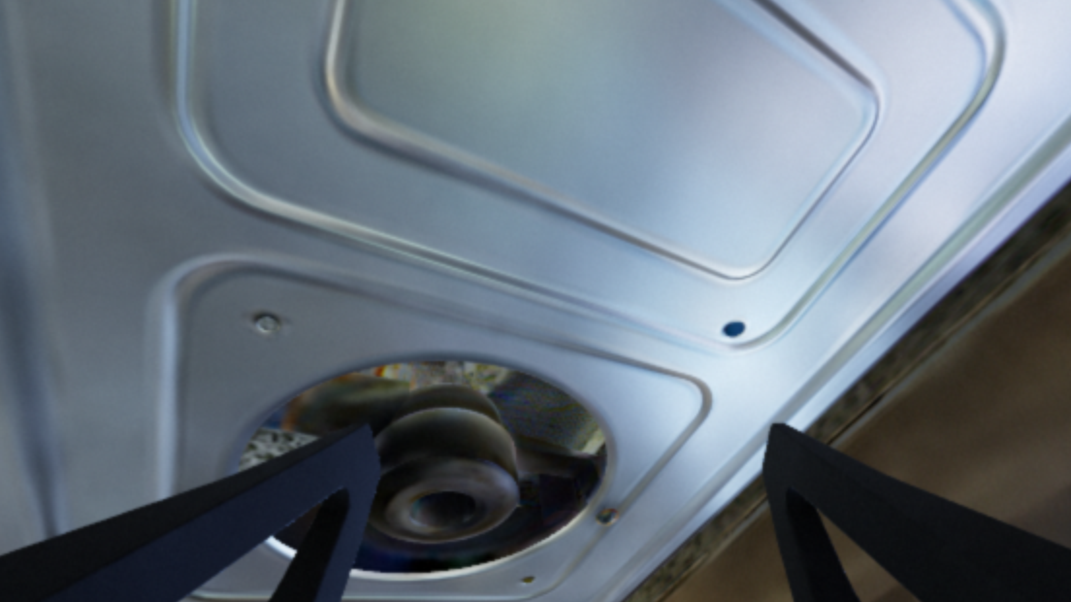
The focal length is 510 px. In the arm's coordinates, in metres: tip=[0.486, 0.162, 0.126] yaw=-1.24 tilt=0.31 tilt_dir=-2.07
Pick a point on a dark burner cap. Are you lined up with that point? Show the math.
Dark burner cap: at (429, 474)
Spot straight below the gripper: (533, 276)
Offset right in the picture ≈ -0.052 m
Offset up in the picture ≈ -0.083 m
Picture right, in the arm's axes = (cos(yaw), sin(yaw)) = (cos(-1.24), sin(-1.24)) = (0.325, -0.946)
Picture up, in the arm's axes = (-sin(yaw), cos(yaw)) = (0.946, 0.325)
Move = offset right × picture right + offset up × picture up = -0.052 × (0.325, -0.946) + (-0.083) × (0.946, 0.325) = (-0.095, 0.022) m
New position = tip + move = (0.486, 0.162) + (-0.095, 0.022) = (0.391, 0.184) m
Length of the move = √((-0.095)² + 0.022²) = 0.098 m
Lined up (within 0.02 m)? 0.098 ≥ 0.02, so no
